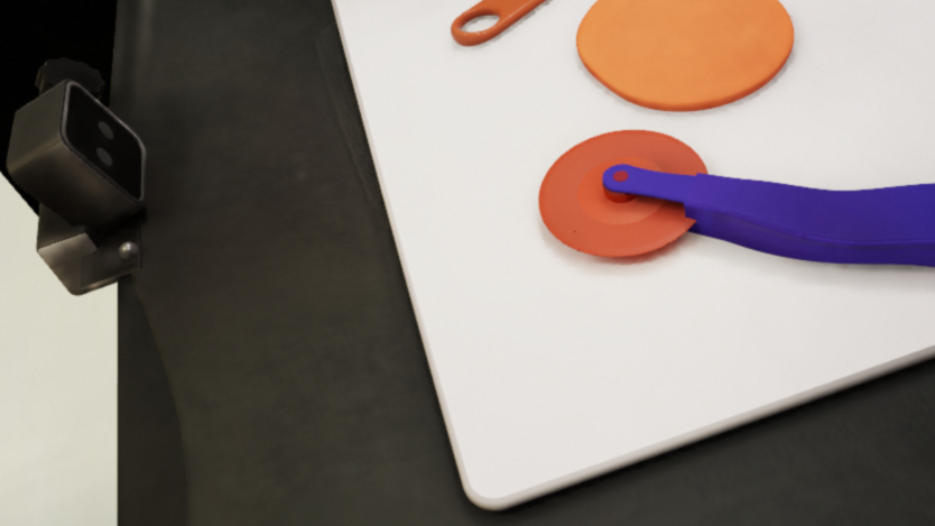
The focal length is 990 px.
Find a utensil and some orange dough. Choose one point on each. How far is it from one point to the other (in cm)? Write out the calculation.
Utensil: at (647, 173), depth ≈ 33.8 cm
Orange dough: at (699, 33), depth ≈ 39.7 cm
Gap in the image plane ≈ 6.4 cm
Depth gap = 39.7 - 33.8 = 5.9 cm
Total distance = sqrt(gap in the image plane^2 + depth gap^2) = sqrt(6.4^2 + 5.9^2) = 8.7 cm
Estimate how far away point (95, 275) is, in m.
0.380
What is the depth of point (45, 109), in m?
0.382
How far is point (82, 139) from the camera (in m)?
0.379
